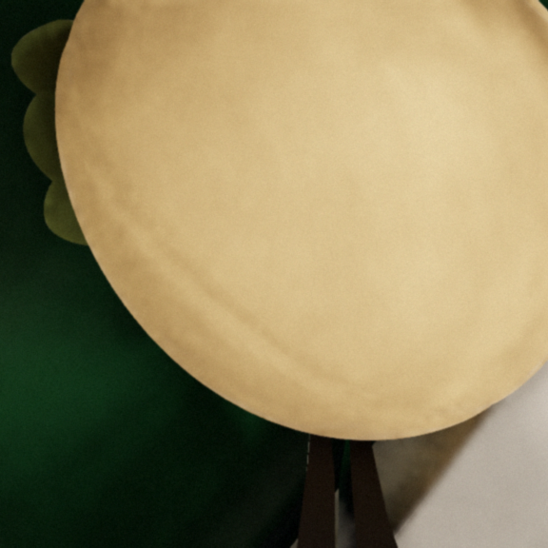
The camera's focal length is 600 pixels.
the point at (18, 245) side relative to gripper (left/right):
Left.
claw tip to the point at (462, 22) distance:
82mm.
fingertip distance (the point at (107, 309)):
61mm.
